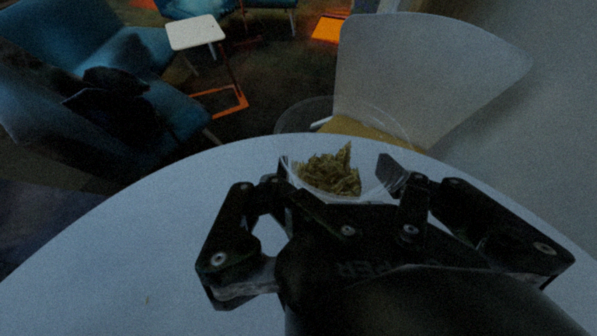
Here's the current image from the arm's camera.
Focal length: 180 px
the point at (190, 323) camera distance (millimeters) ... 183
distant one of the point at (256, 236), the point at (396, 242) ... point at (256, 236)
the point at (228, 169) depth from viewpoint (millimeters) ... 271
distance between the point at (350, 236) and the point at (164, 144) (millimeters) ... 1309
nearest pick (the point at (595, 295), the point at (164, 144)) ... point at (595, 295)
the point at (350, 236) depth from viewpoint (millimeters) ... 70
